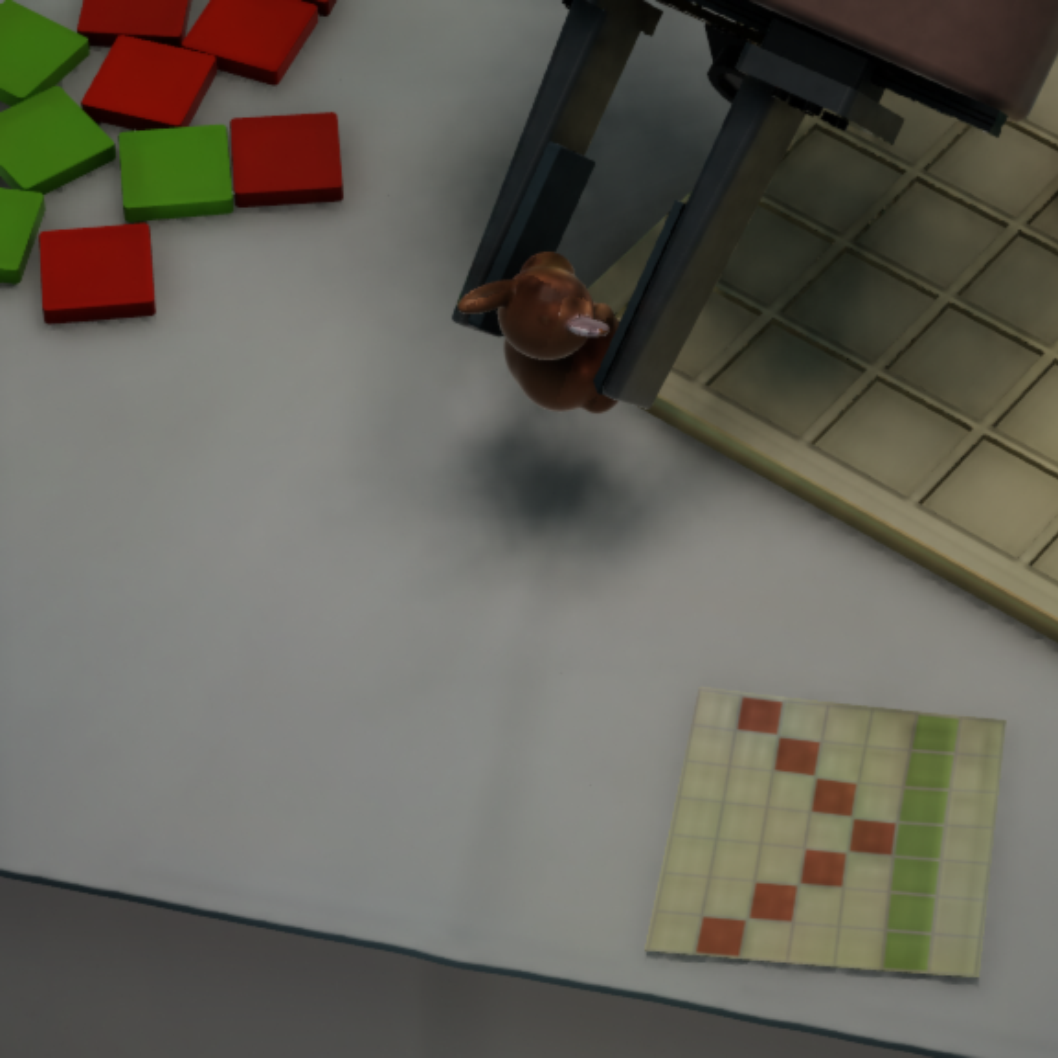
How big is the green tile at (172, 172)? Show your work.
Actual size: about 2.5 cm
Opposite edges: (121, 177), (229, 168)
Apparent size = sqrt((229 - 121)^2 + (177 - 168)^2) = 108 px
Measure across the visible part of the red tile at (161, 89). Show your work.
Actual size: about 2.7 cm
Opposite edges: (95, 75), (202, 99)
Apparent size = sqrt((202 - 95)^2 + (99 - 75)^2) = 110 px
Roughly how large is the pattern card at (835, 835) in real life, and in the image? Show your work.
Actual size: about 6.7 cm
Opposite edges: (672, 818), (991, 852)
Apparent size = sqrt((991 - 672)^2 + (852 - 818)^2) = 321 px
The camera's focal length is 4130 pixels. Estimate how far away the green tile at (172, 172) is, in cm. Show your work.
Depth = focal length * actual size / apparent size = 4130 * 2.5 / 108 = 95.6 cm
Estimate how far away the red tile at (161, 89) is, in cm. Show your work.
Depth = focal length * actual size / apparent size = 4130 * 2.7 / 110 = 101.4 cm
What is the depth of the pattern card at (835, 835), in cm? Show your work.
Depth = focal length * actual size / apparent size = 4130 * 6.7 / 321 = 86.2 cm
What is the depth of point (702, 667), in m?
0.889
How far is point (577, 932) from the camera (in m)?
0.844
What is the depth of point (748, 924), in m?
0.844
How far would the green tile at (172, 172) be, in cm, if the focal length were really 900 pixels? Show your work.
Depth = focal length * actual size / apparent size = 900 * 2.5 / 108 = 20.8 cm
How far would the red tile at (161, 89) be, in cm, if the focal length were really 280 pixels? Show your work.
Depth = focal length * actual size / apparent size = 280 * 2.7 / 110 = 6.9 cm
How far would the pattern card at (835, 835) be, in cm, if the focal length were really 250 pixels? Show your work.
Depth = focal length * actual size / apparent size = 250 * 6.7 / 321 = 5.2 cm
